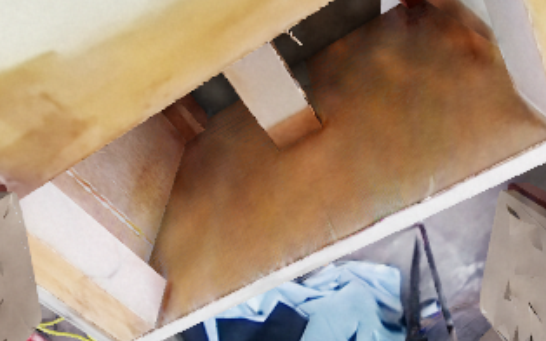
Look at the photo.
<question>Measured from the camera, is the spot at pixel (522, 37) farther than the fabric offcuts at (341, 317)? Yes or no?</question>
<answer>no</answer>
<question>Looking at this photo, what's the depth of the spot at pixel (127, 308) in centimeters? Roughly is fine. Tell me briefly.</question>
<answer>About 34 cm.</answer>
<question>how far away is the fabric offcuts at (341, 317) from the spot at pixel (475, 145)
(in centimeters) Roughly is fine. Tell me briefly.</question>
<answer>About 140 cm apart.</answer>
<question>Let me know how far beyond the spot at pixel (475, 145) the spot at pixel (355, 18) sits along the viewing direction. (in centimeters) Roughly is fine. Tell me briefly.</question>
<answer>by 32 cm</answer>
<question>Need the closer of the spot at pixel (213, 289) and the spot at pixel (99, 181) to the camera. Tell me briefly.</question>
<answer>Pretty sure it's the spot at pixel (213, 289).</answer>
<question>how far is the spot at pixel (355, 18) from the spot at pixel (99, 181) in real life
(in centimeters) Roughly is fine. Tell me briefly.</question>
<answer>Just about 40 cm.</answer>
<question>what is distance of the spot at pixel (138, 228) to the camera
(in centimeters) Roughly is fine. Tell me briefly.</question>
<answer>It's 46 cm away.</answer>
